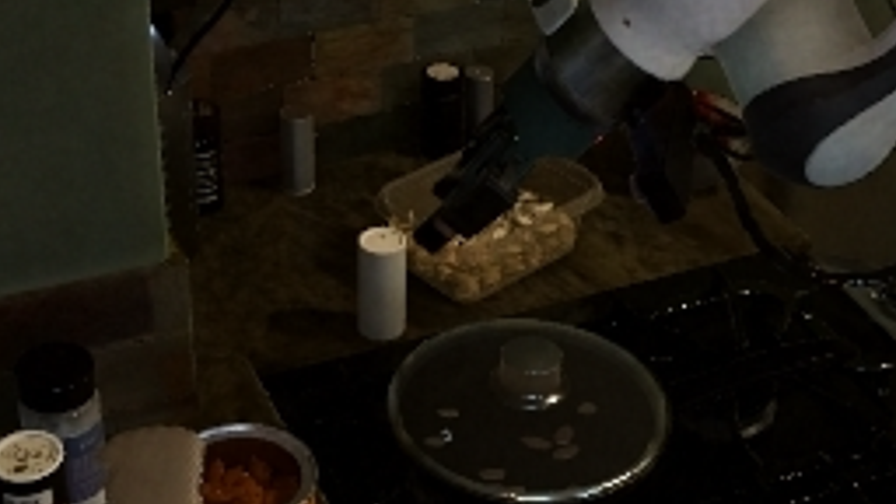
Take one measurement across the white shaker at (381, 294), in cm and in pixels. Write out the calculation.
Real span ≈ 9.5 cm
Endpoints: (381, 227), (381, 338)
Span in pixels = 338 - 227 = 111 px
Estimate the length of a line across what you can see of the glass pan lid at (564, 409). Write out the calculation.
Real span ≈ 19.6 cm
Endpoints: (388, 409), (667, 409)
Span in pixels = 667 - 388 = 279 px
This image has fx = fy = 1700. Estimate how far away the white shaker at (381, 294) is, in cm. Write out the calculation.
Depth = focal length · real span / span in pixels = 1700 · 9.5 / 111 = 145.5 cm
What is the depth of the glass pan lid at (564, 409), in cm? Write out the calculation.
Depth = focal length · real span / span in pixels = 1700 · 19.6 / 279 = 119.4 cm
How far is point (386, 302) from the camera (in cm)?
139.9
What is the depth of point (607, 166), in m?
1.661
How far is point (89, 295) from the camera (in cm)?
100.2
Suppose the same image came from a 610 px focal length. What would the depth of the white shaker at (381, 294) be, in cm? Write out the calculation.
Depth = focal length · real span / span in pixels = 610 · 9.5 / 111 = 52.2 cm
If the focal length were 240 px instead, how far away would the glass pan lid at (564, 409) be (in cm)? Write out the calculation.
Depth = focal length · real span / span in pixels = 240 · 19.6 / 279 = 16.9 cm
